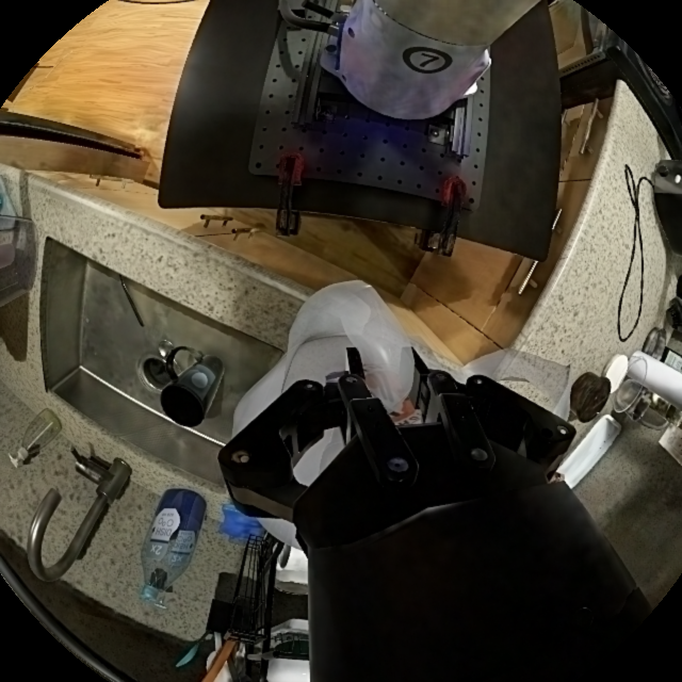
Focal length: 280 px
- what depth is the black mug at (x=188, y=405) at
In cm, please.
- 47.6 centimeters
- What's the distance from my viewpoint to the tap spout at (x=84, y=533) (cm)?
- 29.4 centimeters
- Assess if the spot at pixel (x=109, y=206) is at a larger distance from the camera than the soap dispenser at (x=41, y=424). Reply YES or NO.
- NO
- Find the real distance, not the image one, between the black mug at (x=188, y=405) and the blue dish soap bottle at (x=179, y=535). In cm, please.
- 26.8 centimeters
